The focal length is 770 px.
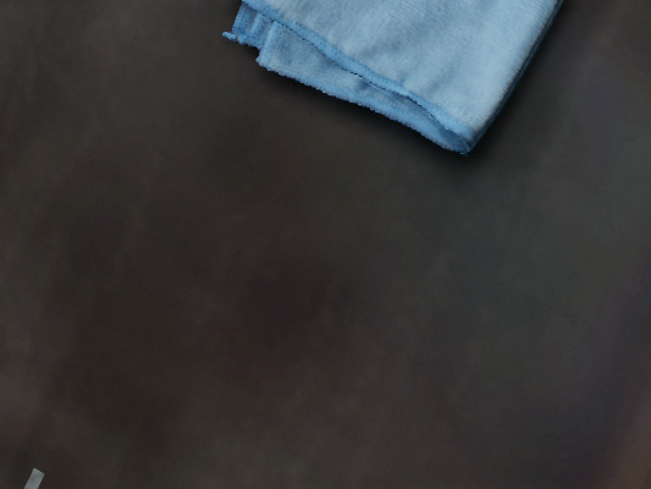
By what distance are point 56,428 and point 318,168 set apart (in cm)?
20.1

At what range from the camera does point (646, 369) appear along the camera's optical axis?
0.395 m

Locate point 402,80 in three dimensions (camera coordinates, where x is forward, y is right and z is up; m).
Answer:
(0.409, 0.041, 0.088)

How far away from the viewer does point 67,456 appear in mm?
419

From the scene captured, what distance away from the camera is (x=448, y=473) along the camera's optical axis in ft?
1.315

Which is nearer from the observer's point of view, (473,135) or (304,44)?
(473,135)

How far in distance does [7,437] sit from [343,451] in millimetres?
184

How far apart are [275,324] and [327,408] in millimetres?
53

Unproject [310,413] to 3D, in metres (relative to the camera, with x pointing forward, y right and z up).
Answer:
(0.410, -0.008, -0.090)

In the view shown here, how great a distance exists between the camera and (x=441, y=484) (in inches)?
15.77

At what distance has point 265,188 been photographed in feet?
1.387

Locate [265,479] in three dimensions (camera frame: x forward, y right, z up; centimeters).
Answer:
(40.9, -3.2, -12.5)

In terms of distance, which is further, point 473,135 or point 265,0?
point 265,0

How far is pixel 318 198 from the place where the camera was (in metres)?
0.420

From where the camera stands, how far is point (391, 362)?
1.341 feet

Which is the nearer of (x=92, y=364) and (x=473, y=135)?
(x=473, y=135)

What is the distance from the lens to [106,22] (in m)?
0.439

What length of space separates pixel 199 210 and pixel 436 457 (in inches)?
7.25

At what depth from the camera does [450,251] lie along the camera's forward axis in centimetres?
41.1

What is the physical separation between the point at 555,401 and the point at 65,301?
270mm

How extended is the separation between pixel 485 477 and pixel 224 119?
239mm
